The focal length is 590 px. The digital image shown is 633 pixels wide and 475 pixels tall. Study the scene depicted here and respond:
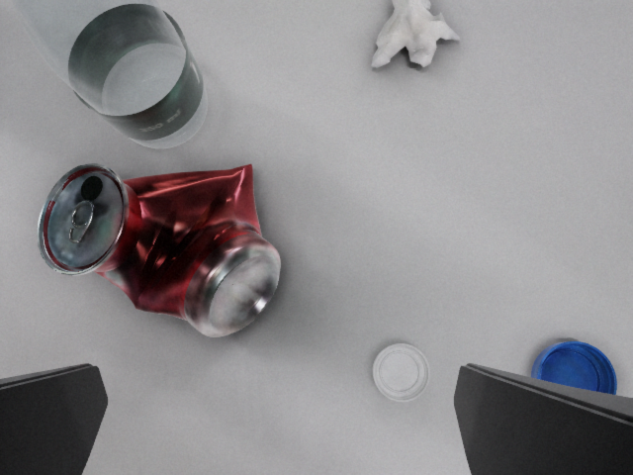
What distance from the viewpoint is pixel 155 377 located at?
328mm

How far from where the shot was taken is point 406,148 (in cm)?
34.7

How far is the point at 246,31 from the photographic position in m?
0.36

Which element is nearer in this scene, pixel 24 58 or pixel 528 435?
pixel 528 435

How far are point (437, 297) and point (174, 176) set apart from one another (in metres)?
0.16

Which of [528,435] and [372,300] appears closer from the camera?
[528,435]

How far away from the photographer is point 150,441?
12.66 inches

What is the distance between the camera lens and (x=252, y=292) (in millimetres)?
322

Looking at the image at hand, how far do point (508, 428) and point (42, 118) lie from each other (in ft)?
1.13

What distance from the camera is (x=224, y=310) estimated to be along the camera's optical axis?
31.1 cm

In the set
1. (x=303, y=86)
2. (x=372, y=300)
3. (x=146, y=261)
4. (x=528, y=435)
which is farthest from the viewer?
(x=303, y=86)

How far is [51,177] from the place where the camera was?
0.35 meters

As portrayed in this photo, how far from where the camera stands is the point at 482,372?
107mm

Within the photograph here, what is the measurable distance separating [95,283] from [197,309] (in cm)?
8.6

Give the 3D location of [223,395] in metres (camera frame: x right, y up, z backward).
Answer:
(-0.051, -0.087, -0.325)

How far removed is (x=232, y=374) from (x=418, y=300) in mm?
111

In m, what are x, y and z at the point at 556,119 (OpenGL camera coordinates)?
(0.141, 0.070, -0.347)
